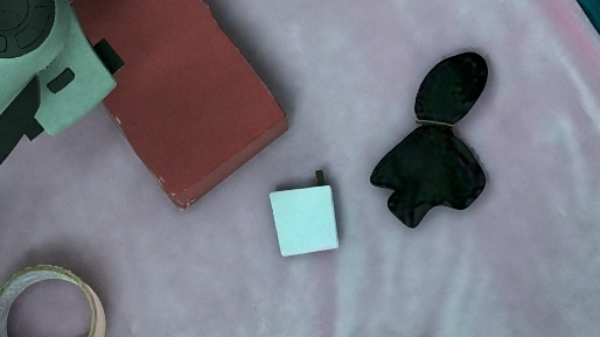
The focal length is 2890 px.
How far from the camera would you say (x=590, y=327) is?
94.22 inches

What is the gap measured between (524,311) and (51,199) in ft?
1.335

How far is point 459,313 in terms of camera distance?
2.401m

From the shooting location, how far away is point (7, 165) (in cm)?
243.9

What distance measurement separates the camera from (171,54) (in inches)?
94.06

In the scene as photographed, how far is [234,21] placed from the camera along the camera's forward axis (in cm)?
244.7

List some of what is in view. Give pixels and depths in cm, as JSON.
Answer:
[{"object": "tape roll", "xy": [47, 271], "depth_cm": 236.9}, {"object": "white power adapter", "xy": [293, 213], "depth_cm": 239.4}]

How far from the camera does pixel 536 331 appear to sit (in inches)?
94.29

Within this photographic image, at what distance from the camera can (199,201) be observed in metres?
2.426

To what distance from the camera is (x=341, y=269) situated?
7.910 ft

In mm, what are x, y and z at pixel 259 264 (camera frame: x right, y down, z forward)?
(-34, 80, 2415)

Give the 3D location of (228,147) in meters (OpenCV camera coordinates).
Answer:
(-0.059, -0.017, 2.375)

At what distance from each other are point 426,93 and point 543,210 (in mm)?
138

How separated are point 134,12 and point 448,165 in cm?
29.0

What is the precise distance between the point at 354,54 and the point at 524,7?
0.149m
